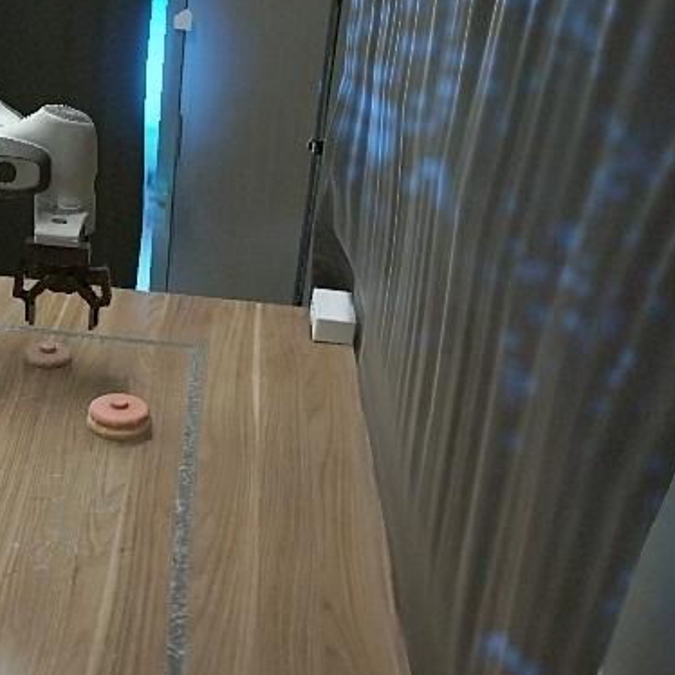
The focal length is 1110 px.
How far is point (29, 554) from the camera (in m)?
1.319
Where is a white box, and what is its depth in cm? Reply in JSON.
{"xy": [334, 325], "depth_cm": 193.5}
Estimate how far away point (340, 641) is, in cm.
124.6
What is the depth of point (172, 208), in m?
3.228
